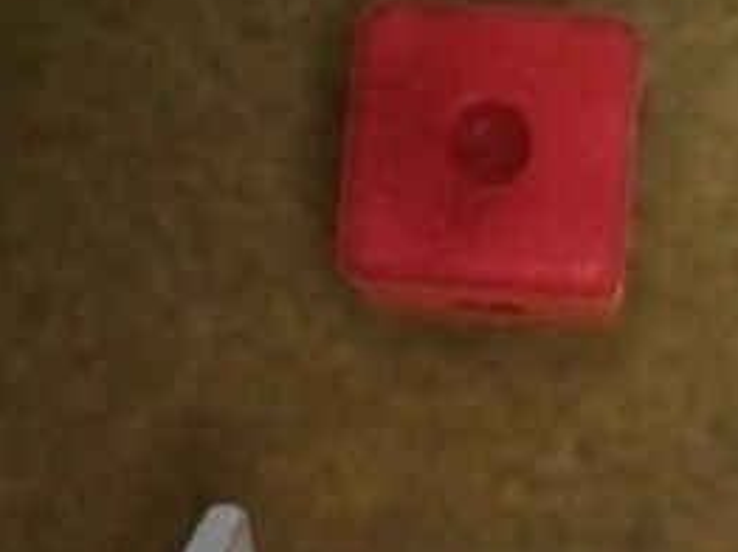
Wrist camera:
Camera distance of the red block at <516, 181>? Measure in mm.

166 millimeters

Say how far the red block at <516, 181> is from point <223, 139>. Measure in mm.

56 millimeters

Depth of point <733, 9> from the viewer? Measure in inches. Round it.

8 inches

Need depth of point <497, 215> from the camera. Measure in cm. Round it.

17 centimeters

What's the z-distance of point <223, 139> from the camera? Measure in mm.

208 millimeters

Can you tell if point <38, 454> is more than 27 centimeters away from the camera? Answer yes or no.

No

